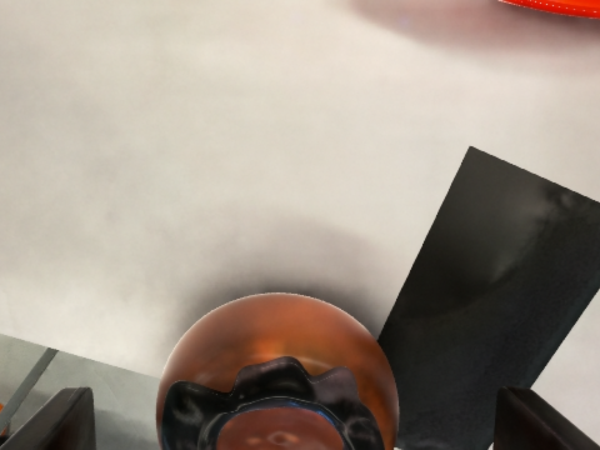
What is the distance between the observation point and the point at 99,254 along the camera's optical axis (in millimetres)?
107

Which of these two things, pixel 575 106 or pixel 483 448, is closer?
pixel 575 106

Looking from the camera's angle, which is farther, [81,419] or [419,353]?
[419,353]

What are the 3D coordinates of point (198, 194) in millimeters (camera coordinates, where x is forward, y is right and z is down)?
(104, -25, -7)

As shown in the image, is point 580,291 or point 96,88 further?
point 580,291

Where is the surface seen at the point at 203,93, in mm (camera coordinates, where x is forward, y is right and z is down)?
(97, -22, -30)

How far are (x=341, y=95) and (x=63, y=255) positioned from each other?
0.260ft

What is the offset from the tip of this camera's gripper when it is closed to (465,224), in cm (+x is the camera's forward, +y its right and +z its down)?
(0.3, 4.3, -4.3)

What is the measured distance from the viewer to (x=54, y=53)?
92 mm

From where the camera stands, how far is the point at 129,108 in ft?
0.317

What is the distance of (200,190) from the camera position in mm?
104

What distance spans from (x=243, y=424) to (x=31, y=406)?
4.206ft

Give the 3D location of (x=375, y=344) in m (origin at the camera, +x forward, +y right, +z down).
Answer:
(0.106, 0.018, 0.029)

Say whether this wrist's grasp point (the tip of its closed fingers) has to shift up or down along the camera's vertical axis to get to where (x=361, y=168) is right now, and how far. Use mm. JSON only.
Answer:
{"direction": "up", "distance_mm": 57}

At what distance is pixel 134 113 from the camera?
0.318 feet

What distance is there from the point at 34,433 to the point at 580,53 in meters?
0.134

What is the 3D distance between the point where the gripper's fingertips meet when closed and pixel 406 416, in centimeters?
4.1

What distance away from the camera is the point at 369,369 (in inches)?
3.82

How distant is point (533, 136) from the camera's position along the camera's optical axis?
0.104m

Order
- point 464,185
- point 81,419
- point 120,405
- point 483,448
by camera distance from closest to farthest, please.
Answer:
point 81,419
point 464,185
point 483,448
point 120,405

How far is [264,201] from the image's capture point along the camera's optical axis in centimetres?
10.5

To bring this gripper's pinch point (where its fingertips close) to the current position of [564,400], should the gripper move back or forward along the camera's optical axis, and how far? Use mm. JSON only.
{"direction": "forward", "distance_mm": 23}

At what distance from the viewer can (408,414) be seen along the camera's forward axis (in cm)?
12.8

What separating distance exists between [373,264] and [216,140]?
0.050 metres

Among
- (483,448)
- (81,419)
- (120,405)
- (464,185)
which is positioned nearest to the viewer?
(81,419)

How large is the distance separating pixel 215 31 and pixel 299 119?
2.6 cm

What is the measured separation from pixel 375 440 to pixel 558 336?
0.062 metres
